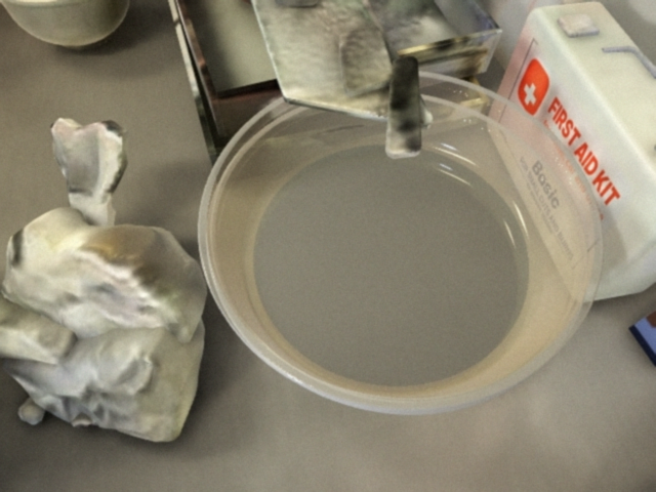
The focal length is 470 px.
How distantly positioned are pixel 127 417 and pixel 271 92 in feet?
0.850

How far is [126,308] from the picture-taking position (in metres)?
0.293

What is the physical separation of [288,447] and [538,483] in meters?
0.161

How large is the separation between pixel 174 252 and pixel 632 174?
29.2 cm

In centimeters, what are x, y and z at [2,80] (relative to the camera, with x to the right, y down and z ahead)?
(-33.6, -17.1, 48.7)

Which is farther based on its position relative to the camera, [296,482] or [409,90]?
[409,90]

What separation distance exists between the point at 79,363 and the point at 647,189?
0.357 meters

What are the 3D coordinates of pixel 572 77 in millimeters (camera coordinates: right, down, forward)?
(168, -116, 325)

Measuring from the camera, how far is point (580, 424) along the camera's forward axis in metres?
0.318

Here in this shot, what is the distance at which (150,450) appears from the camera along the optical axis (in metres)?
0.306

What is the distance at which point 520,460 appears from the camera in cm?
30.6

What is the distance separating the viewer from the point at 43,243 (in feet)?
1.004

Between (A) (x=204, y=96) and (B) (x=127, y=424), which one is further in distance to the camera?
(A) (x=204, y=96)

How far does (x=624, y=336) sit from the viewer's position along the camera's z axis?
0.351 metres

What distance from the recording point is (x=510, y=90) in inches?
15.91

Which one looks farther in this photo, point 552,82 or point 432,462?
point 552,82

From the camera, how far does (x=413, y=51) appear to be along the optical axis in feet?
1.311
